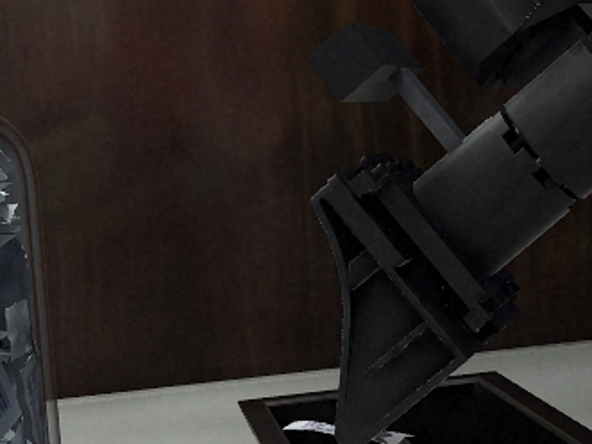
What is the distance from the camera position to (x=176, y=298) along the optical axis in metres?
1.197

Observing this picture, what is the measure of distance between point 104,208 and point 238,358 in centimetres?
15.1

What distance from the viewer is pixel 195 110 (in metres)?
1.190

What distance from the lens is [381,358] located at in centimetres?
71.5

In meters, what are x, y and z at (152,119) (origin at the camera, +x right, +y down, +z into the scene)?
(-0.105, -0.077, 1.187)

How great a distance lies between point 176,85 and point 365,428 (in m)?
0.514

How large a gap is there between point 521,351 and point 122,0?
0.405m

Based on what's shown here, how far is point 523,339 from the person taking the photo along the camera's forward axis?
122.9 cm

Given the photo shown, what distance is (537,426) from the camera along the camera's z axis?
0.967m

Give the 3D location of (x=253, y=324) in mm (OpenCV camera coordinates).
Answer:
(-32, 78, 1205)

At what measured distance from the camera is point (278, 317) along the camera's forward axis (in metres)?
1.207

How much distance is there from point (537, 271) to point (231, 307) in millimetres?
240

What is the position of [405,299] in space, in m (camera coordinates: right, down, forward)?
(0.049, 0.035, 0.714)

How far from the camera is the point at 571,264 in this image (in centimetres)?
123.0

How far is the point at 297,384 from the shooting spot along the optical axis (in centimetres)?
117.3

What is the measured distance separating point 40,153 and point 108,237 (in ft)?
0.258

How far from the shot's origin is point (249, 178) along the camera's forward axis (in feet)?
3.928
